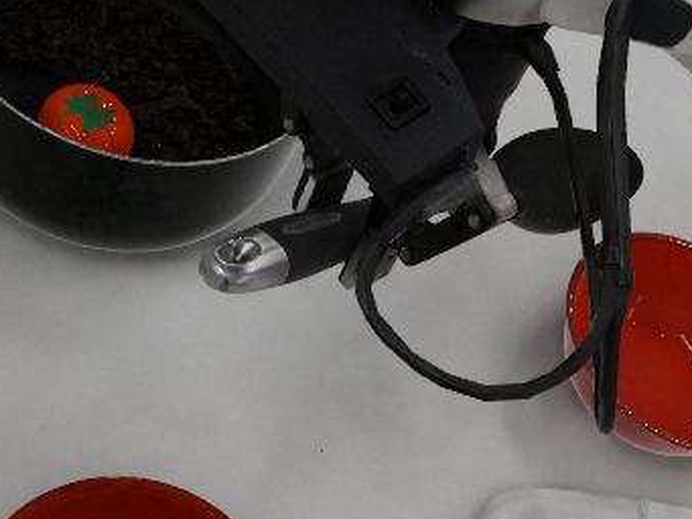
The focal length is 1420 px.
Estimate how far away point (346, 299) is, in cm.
89.8
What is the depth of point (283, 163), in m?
0.857
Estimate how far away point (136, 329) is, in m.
0.839
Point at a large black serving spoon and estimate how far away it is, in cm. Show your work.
Position in the image: (248, 252)
Endpoints: (278, 217), (299, 279)
Size in pixels = sqrt((299 - 278)^2 + (279 - 217)^2) = 65 px
Physical size ≈ 2.9 cm
Distance from the camera = focal length * physical size / size in pixels = 1420 * 2.9 / 65 = 63.4 cm
